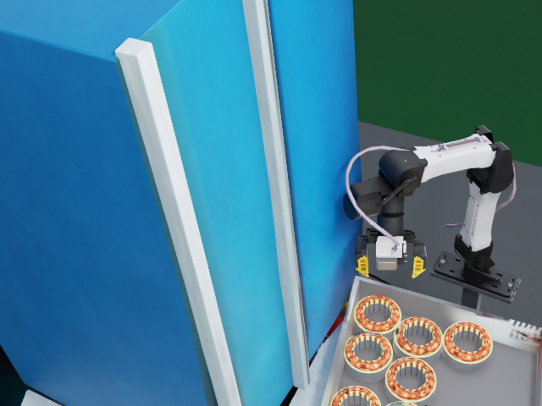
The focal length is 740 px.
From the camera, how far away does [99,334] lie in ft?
4.41

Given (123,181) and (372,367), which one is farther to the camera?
(372,367)

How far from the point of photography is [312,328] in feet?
5.53

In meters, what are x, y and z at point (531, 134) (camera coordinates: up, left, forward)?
(0.303, -1.157, 3.263)

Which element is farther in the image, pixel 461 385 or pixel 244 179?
pixel 461 385

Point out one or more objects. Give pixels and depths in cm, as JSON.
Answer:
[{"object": "stator", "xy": [412, 367], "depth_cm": 167.1}]

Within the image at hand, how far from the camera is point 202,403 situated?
1.32m

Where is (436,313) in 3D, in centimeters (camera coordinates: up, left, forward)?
(-26.5, -39.7, 176.3)

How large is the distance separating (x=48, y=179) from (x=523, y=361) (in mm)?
1179

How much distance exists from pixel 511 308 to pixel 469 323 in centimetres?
101.9

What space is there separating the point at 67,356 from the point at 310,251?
539 millimetres

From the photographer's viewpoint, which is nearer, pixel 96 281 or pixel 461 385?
pixel 96 281

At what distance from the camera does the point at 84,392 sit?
160.7 cm

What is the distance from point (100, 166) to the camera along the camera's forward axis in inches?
37.73

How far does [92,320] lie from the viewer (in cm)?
131.8

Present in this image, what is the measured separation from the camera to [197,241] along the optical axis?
40.39 inches

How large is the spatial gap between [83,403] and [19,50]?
1022 mm

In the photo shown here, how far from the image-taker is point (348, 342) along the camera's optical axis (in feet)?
5.62
